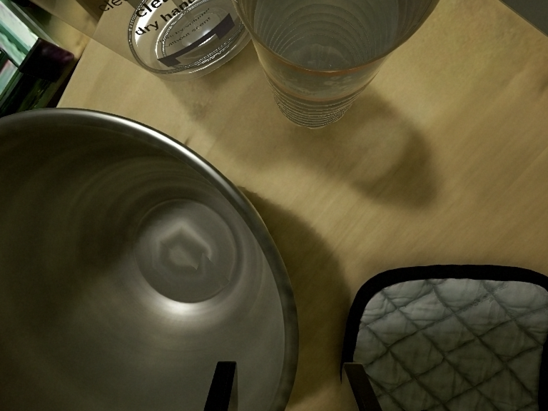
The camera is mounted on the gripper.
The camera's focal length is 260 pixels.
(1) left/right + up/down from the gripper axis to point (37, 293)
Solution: Left 188 mm; down 19 mm.
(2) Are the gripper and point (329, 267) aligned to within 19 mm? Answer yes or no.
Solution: No.
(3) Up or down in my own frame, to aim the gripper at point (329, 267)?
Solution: Down.
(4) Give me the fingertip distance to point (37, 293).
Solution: Around 214 mm.
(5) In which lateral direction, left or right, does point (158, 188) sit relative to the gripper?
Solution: Left.
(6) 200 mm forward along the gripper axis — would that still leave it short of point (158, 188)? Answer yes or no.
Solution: No.
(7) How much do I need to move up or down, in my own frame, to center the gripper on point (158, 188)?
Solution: Up 57 mm.
